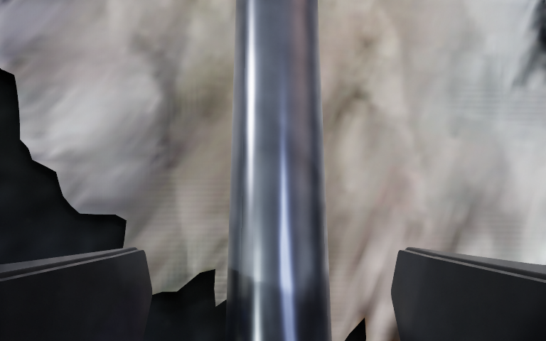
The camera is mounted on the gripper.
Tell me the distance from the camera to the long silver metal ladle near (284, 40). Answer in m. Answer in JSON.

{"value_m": 0.122}

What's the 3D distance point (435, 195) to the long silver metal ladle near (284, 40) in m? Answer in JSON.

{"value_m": 0.083}

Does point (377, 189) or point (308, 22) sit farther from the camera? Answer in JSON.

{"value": "point (377, 189)"}

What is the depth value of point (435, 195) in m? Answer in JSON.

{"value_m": 0.179}

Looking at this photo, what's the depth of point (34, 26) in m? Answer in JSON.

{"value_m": 0.177}

